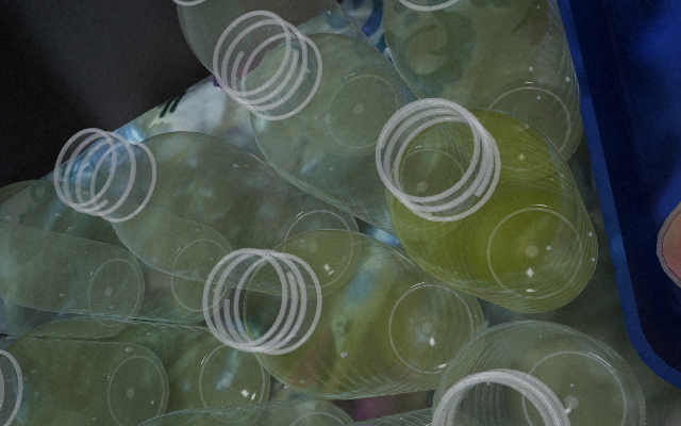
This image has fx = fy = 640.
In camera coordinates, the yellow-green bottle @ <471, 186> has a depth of 169 mm.
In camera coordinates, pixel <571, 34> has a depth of 310 mm.
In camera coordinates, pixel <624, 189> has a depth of 296 mm.
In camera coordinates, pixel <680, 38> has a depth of 318 mm.
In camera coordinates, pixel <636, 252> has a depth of 287 mm.
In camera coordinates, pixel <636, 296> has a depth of 276 mm.
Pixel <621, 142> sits 309 mm from the camera.
